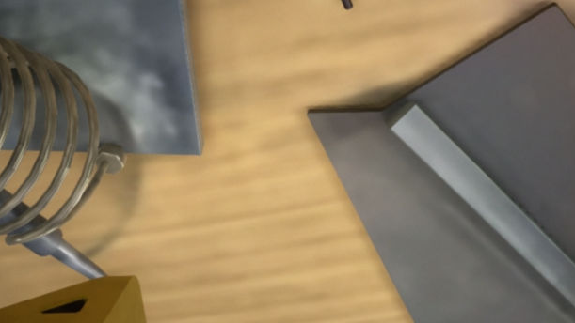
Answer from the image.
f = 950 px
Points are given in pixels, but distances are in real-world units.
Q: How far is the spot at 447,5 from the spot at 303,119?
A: 2.2 inches or so.
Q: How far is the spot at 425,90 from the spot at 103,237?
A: 4.7 inches or so.
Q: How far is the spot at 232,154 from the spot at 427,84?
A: 2.5 inches or so.
